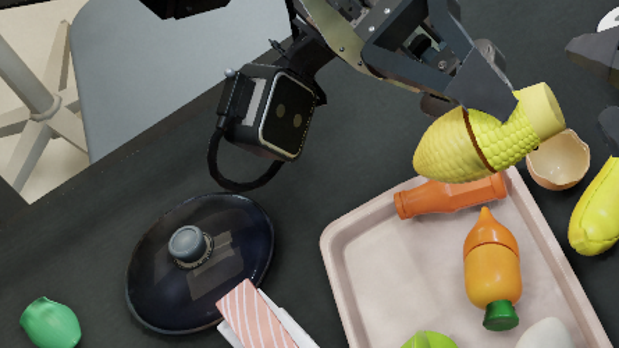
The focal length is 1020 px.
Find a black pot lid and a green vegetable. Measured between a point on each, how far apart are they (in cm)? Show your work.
Black pot lid: pixel (159, 266), depth ≈ 74.4 cm
Green vegetable: pixel (41, 329), depth ≈ 75.1 cm
Gap in the image plane ≈ 10.0 cm
Depth gap = 75.1 - 74.4 = 0.7 cm
Distance = √(gap in the image plane² + depth gap²) = √(10.0² + 0.7²) = 10.0 cm
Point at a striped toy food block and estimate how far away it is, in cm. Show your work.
Pixel: (242, 311)
Edge pixels: (237, 338), (273, 311)
Size in pixels = √((273 - 237)² + (338 - 311)²) = 45 px
True size ≈ 2.7 cm
Depth = focal length · true size / size in pixels = 1020 · 2.7 / 45 = 61.2 cm
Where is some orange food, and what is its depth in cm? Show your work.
Pixel: (497, 231)
Edge pixels: (467, 235), (512, 235)
Size in pixels = 512 - 467 = 45 px
True size ≈ 2.9 cm
Depth = focal length · true size / size in pixels = 1020 · 2.9 / 45 = 65.7 cm
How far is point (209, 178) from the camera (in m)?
0.811
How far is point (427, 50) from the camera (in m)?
0.585
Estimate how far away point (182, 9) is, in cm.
58.8
